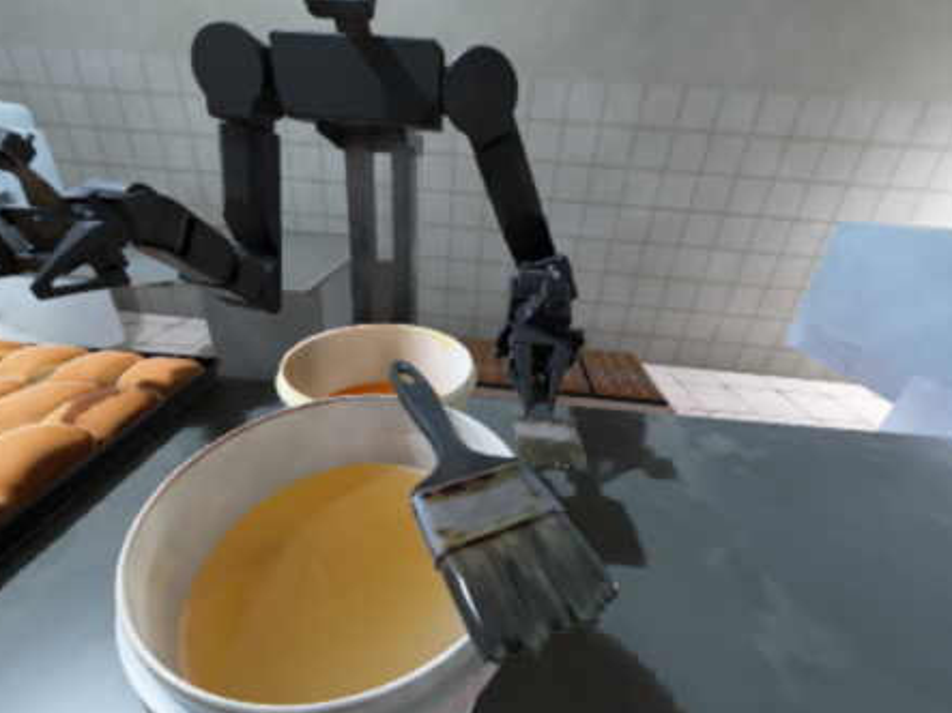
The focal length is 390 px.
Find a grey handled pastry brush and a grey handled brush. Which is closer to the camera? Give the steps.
Grey handled pastry brush: pixel (544, 437), depth ~ 37.5 cm
Grey handled brush: pixel (491, 565), depth ~ 14.8 cm
Comparison: 14.8 < 37.5
Answer: grey handled brush
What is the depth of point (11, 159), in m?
0.37
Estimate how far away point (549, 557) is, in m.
0.15
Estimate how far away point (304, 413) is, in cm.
25.7
